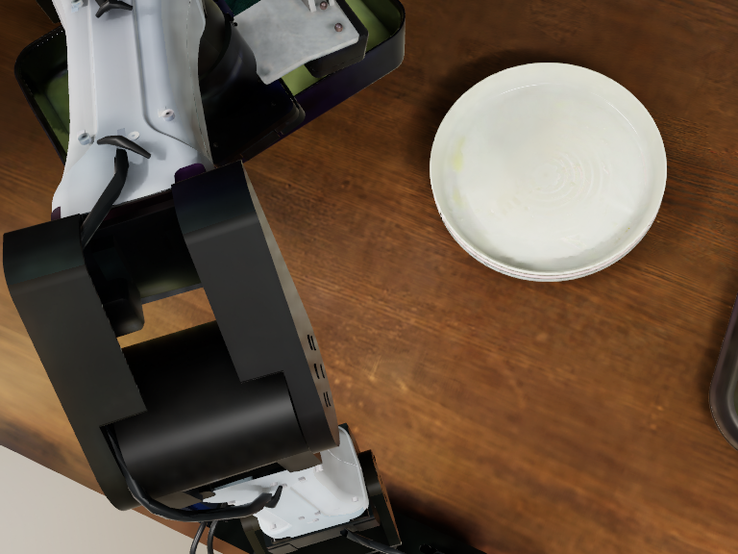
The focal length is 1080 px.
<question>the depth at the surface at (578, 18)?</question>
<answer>Somewhere near 93.5 centimetres.</answer>
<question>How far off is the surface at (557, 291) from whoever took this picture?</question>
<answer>85.4 centimetres or so.</answer>
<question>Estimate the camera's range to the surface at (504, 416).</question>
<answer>Roughly 82.6 centimetres from the viewpoint.</answer>
